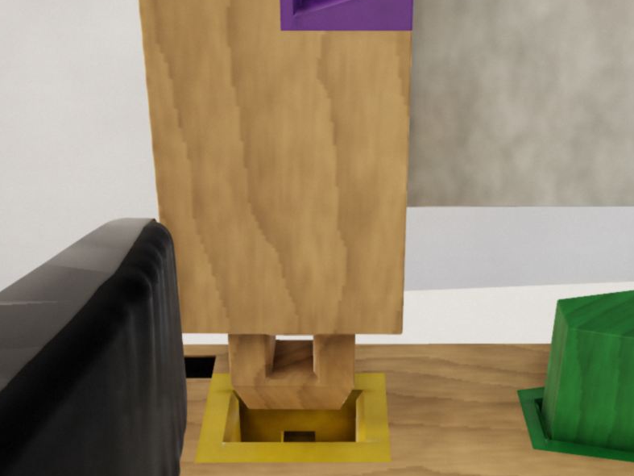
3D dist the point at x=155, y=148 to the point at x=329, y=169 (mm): 20
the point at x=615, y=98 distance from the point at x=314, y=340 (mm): 59
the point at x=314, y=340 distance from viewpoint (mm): 137
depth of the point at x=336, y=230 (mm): 118
